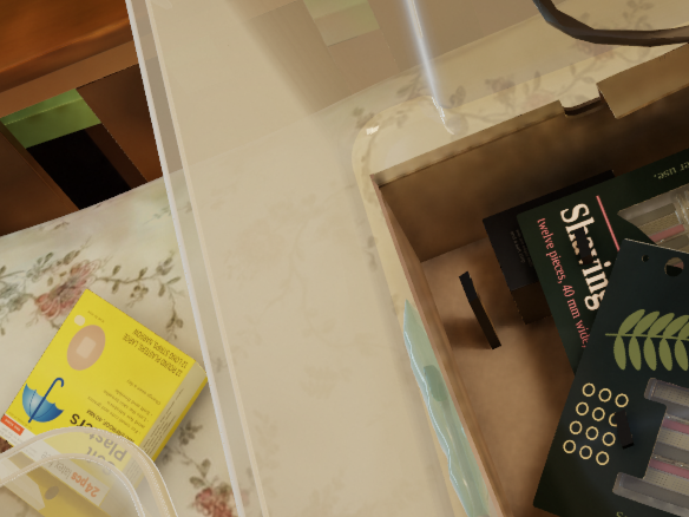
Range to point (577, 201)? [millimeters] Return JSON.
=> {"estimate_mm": 739}
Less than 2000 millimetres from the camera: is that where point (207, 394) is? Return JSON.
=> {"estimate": true}
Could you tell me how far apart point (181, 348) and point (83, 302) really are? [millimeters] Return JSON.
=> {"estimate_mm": 58}
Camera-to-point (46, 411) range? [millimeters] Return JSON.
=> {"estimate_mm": 802}
